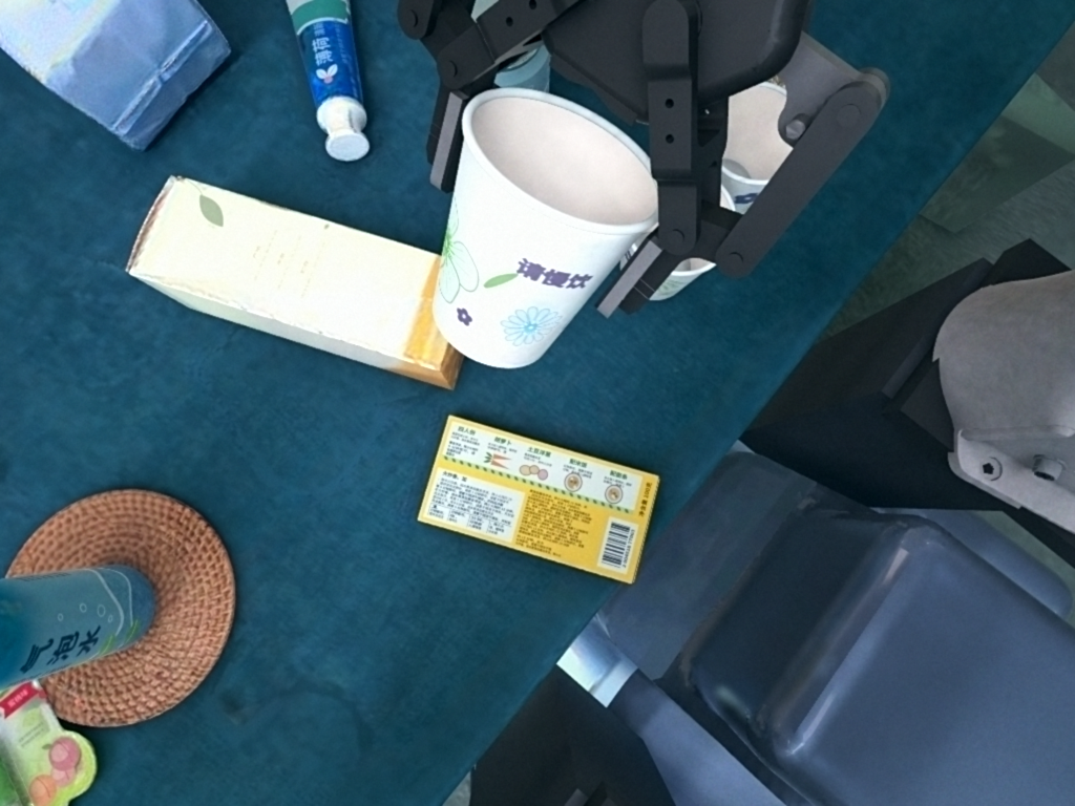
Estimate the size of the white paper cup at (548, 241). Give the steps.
Actual size ~ 9.9 cm
Opposite edges: (529, 363), (571, 101)
Size in pixels = sqrt((571 - 529)**2 + (363 - 101)**2) = 265 px
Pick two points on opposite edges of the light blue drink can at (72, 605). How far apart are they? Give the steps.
Actual size ~ 5.5 cm
Opposite edges: (68, 570), (80, 664)
Size in pixels = sqrt((80 - 68)**2 + (664 - 570)**2) = 95 px
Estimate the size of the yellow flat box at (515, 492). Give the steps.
Actual size ~ 15.3 cm
Opposite edges: (432, 468), (646, 530)
Size in pixels = sqrt((646 - 432)**2 + (530 - 468)**2) = 223 px
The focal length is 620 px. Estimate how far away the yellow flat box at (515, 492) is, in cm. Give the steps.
Distance = focal length * actual size / size in pixels = 620 * 15.3 / 223 = 42.5 cm
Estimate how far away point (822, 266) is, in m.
0.478
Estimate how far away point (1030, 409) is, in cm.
37.9
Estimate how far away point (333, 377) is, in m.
0.456
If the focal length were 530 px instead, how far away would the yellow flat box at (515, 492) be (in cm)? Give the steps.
Distance = focal length * actual size / size in pixels = 530 * 15.3 / 223 = 36.4 cm
